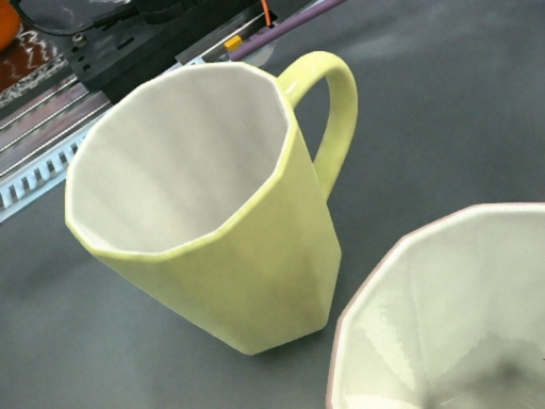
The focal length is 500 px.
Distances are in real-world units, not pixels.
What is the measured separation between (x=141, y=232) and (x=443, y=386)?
0.440 ft

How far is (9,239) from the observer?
33.9cm

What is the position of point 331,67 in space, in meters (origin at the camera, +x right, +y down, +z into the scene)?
(0.023, -0.052, 0.190)

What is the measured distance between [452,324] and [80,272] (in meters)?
0.226

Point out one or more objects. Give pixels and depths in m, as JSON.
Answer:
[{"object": "light green mug", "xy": [263, 239], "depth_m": 0.152}]

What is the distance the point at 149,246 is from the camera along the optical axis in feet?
0.697

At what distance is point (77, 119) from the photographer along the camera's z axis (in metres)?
0.398

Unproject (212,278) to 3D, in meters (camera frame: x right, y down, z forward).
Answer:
(-0.019, 0.023, 0.155)

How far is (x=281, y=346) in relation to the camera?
0.234 m

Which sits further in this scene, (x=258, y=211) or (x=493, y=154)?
(x=493, y=154)

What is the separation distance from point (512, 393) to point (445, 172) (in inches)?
4.49

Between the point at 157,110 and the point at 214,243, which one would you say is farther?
the point at 157,110

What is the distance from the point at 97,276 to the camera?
29.5cm

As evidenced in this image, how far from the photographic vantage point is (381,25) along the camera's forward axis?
34.0 centimetres

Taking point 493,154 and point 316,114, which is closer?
point 493,154

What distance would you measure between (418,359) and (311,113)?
187 millimetres

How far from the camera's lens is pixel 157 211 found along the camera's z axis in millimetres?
218

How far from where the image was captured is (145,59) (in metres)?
0.387
